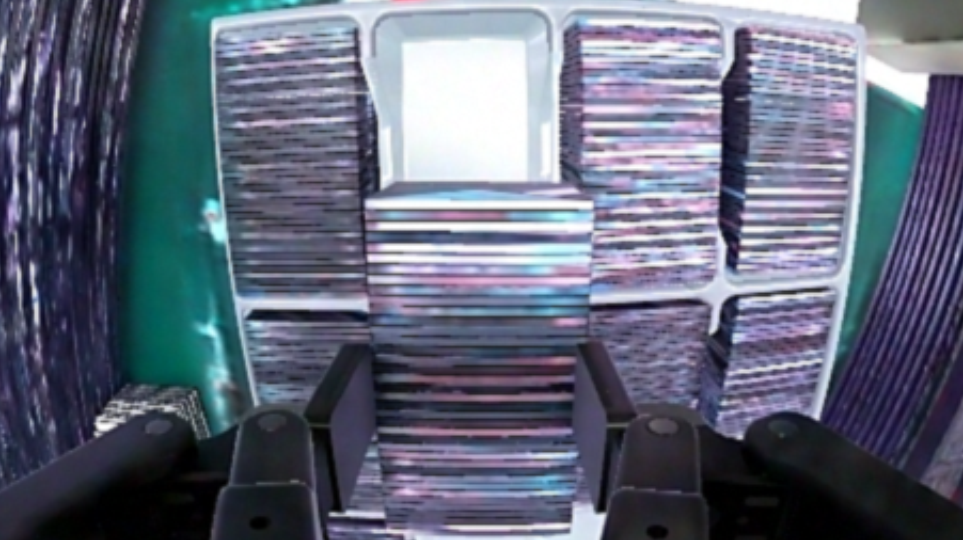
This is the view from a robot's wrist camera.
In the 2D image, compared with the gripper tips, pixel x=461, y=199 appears higher.
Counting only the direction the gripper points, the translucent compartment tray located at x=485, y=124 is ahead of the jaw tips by 96 mm.
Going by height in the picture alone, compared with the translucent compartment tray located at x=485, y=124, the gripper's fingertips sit lower.
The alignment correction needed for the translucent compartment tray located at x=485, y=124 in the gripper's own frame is 3 mm right and 61 mm up.
